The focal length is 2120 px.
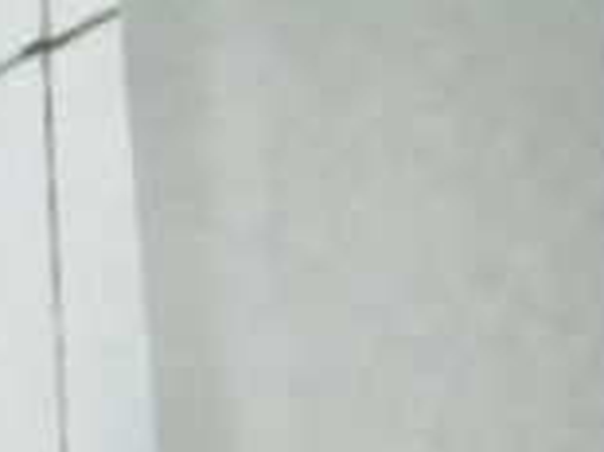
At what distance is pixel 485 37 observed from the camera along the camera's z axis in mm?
85

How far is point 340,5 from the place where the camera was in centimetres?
8.7

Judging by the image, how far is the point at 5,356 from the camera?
575 millimetres

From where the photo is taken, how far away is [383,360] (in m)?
0.094

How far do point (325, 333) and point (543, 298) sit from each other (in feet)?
0.035

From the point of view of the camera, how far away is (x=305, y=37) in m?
0.088

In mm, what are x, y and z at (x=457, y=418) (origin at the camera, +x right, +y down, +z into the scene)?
(7, 9, 94)

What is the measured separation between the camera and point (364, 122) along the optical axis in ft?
0.293

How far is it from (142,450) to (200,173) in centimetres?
58.4

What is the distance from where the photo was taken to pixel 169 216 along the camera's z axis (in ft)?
0.311

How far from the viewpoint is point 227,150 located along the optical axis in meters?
0.092

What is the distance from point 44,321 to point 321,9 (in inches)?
20.22

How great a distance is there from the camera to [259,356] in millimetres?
97

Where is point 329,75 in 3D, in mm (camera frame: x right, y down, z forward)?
(1, -6, 89)

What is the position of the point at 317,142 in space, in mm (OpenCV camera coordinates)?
(1, -4, 90)
